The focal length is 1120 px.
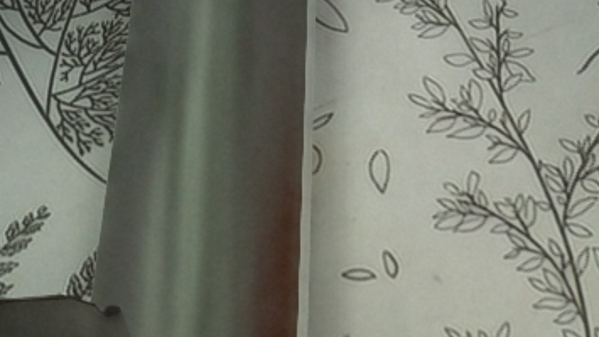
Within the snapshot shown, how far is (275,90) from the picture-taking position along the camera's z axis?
178 millimetres

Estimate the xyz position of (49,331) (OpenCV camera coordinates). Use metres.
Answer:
(-0.016, 0.010, 0.072)

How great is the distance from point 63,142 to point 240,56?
4.6 centimetres

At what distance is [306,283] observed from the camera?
0.172 m

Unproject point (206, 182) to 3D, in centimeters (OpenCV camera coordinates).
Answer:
(-1.4, 0.2, 16.7)

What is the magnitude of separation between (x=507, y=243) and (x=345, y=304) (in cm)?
2.8

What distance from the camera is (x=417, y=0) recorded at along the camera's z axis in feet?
0.689

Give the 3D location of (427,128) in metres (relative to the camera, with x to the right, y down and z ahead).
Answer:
(0.023, -0.007, 0.196)

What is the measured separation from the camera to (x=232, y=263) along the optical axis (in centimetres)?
16.0

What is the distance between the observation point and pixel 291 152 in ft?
0.570

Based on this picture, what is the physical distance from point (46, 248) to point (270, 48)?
5.4cm

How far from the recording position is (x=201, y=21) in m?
0.184

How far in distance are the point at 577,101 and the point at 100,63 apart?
0.090 m

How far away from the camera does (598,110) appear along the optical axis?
191 mm

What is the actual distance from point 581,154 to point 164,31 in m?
0.072

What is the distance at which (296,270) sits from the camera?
0.164 m

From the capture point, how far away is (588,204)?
0.598 feet
